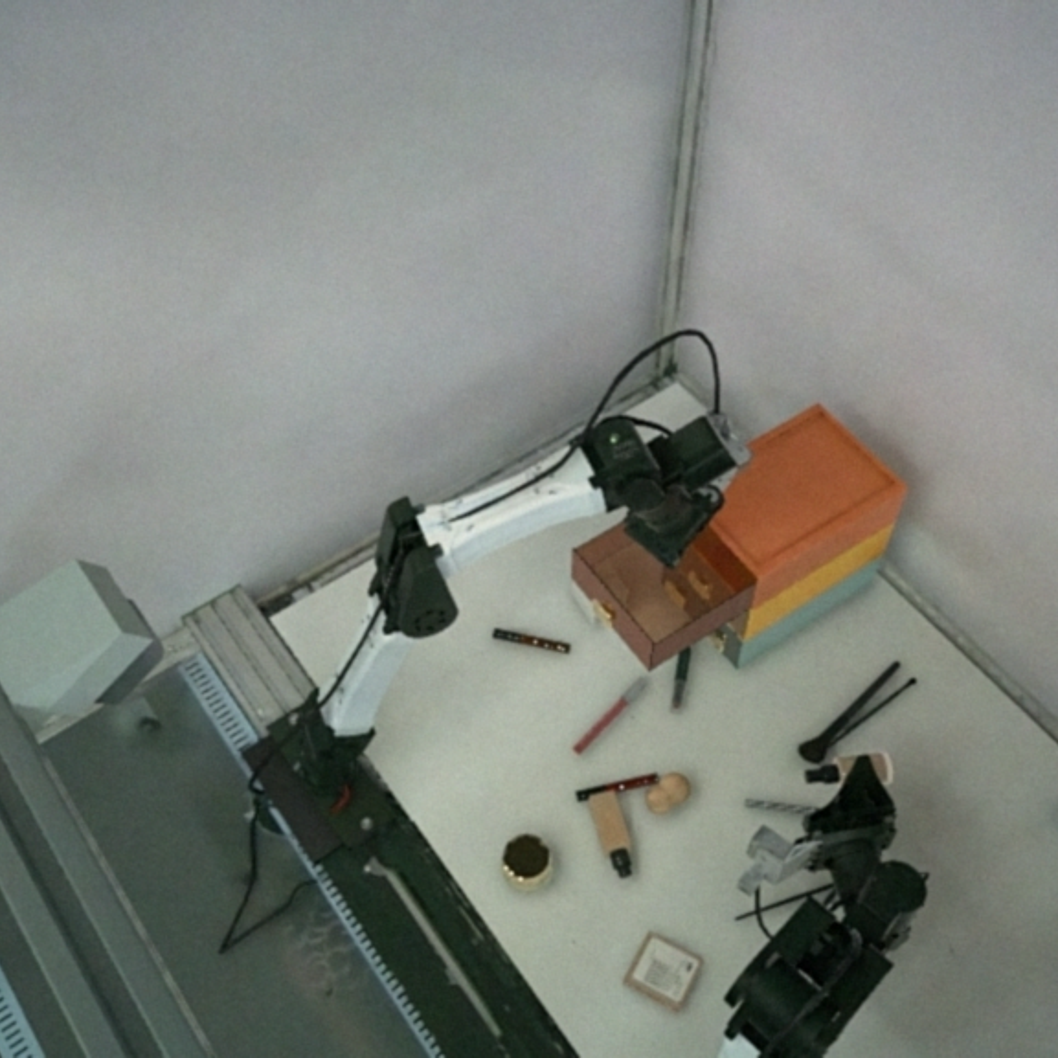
The Euclidean distance from the black powder brush at (816, 750) to the square palette at (664, 979) measures 0.34m.
The square palette is roughly 0.07m across.
